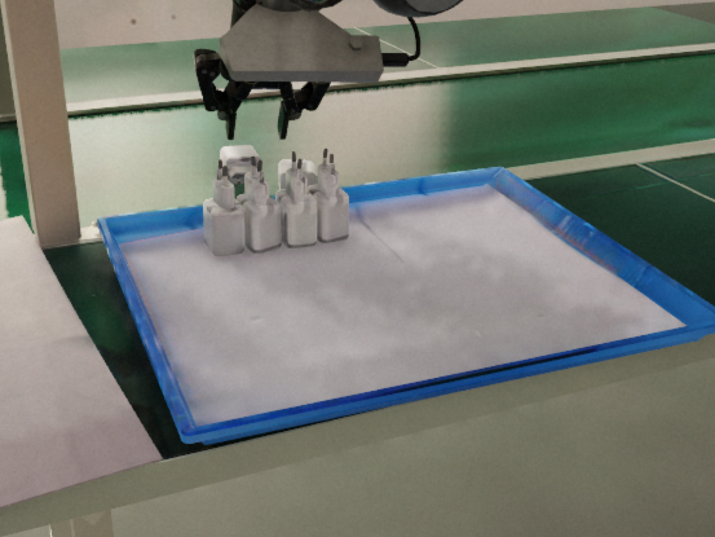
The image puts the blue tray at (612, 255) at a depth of 33.0 inches.
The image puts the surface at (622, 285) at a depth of 31.6 inches.
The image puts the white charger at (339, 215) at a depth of 33.8 inches.
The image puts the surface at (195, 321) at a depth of 28.7 inches.
